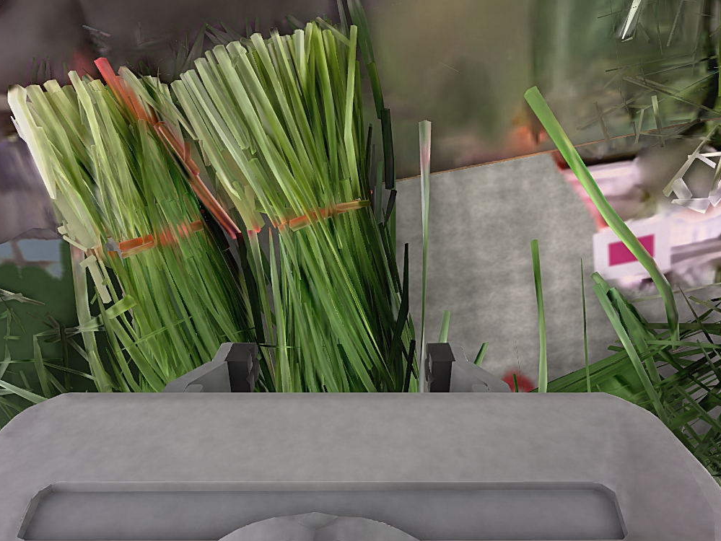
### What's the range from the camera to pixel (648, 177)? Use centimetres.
29.7 centimetres

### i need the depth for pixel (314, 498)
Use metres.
0.110 metres

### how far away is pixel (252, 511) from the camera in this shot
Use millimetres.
107 millimetres

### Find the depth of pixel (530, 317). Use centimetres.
33.1 centimetres

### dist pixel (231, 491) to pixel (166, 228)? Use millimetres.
205 millimetres

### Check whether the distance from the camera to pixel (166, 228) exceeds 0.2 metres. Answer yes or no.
yes

